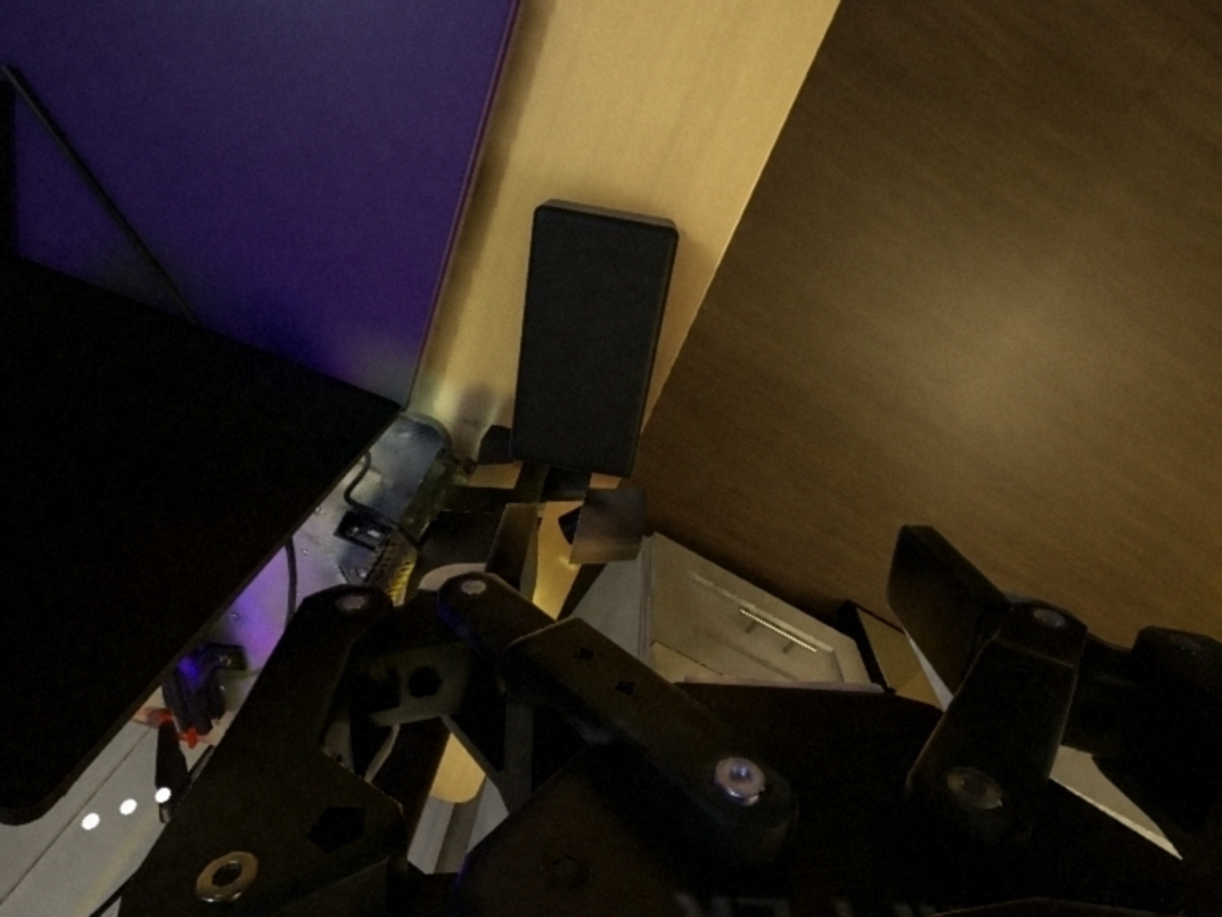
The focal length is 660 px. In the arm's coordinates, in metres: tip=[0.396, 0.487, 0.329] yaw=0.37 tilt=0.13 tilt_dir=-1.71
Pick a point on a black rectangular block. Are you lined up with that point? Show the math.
Black rectangular block: at (597, 304)
Where the gripper would land: (682, 310)
Error right in the picture ≈ -0.047 m
Error up in the picture ≈ 0.011 m
Picture right, in the arm's axes = (cos(yaw), sin(yaw)) = (cos(0.37), sin(0.37)) = (0.932, 0.362)
Picture up, in the arm's axes = (-sin(yaw), cos(yaw)) = (-0.362, 0.932)
Move = error right × picture right + error up × picture up = -0.047 × (0.932, 0.362) + 0.011 × (-0.362, 0.932) = (-0.048, -0.007) m
Goal = tip + move = (0.396, 0.487) + (-0.048, -0.007) = (0.348, 0.480) m
Distance to move = √((-0.048)² + (-0.007)²) = 0.049 m
Lined up (within 0.02 m)? 0.049 ≥ 0.02, so no
